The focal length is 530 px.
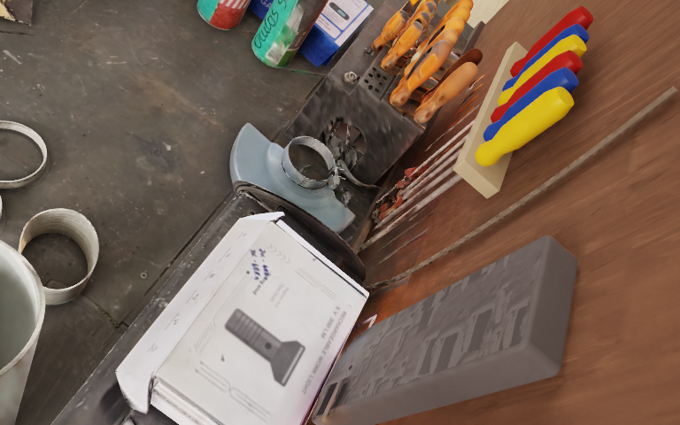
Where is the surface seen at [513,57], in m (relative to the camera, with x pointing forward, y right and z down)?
(0.583, 0.190, -0.168)

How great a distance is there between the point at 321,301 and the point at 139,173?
301 mm

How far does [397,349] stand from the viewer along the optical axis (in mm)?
355

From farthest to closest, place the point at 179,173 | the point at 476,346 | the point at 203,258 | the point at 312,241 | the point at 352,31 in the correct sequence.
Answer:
the point at 352,31
the point at 179,173
the point at 312,241
the point at 203,258
the point at 476,346

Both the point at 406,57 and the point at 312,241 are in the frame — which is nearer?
the point at 312,241

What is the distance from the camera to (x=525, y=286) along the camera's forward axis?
27.5cm

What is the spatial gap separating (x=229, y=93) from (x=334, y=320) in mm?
420

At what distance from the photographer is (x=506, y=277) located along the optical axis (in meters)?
0.299

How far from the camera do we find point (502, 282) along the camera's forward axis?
0.298 m

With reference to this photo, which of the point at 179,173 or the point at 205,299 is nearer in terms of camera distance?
the point at 205,299

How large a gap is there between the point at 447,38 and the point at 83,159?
0.439 m

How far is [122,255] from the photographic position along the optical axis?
57.6 centimetres

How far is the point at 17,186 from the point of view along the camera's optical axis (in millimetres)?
550

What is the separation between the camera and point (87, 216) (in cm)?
57.6

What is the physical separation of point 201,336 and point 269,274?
80 millimetres

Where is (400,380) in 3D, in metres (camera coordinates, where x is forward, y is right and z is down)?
(0.321, 0.036, 0.101)

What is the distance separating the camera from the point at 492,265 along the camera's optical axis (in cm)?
32.2
